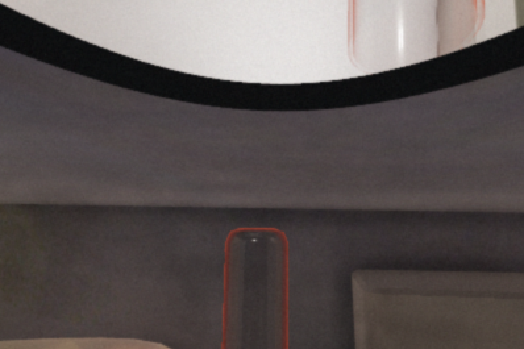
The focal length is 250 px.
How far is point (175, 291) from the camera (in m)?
0.10
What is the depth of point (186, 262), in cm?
10.3
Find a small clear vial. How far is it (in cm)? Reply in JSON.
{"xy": [267, 304], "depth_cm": 6.0}
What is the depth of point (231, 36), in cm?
8.3
